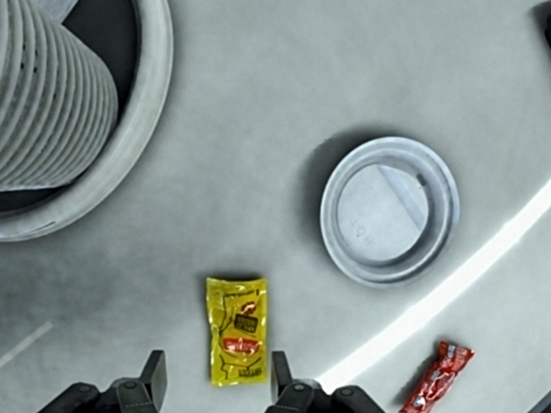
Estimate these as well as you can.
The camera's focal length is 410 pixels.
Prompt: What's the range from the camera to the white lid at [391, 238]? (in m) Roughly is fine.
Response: About 0.26 m.

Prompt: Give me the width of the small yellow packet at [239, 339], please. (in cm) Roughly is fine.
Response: About 3 cm.

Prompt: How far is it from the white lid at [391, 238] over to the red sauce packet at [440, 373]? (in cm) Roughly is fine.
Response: About 11 cm apart.

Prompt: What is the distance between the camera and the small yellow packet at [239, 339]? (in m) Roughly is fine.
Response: It's about 0.26 m away.

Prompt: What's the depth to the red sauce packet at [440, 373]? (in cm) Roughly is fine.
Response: Roughly 26 cm.

